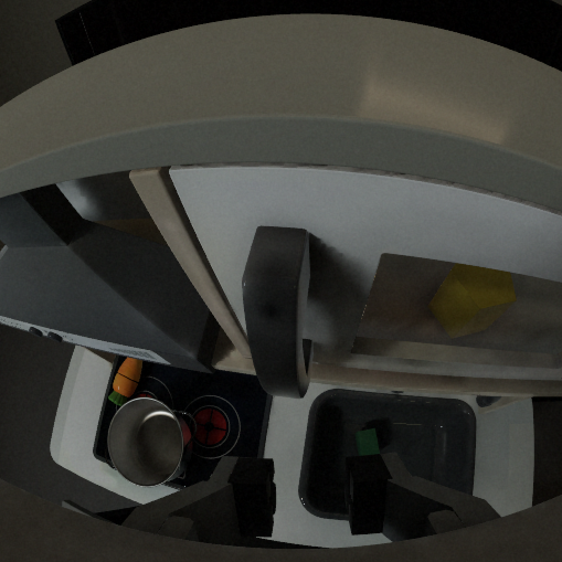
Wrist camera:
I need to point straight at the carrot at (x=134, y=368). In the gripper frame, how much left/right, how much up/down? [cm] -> Left 25.8 centimetres, down 3.7 centimetres
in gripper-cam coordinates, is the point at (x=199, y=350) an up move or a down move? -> Up
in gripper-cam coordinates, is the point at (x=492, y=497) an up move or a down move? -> Down
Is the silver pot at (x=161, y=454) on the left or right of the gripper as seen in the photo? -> Left
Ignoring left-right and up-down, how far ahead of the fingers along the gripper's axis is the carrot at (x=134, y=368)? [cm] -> 32.0 centimetres
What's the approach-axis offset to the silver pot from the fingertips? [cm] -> 29.0 centimetres
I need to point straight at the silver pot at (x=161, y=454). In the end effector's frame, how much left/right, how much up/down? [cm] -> Left 21.0 centimetres, down 15.6 centimetres
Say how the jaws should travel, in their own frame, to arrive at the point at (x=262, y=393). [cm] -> Left 6.4 centimetres, down 6.7 centimetres, forward 33.1 centimetres
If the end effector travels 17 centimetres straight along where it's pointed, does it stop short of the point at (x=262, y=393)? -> Yes
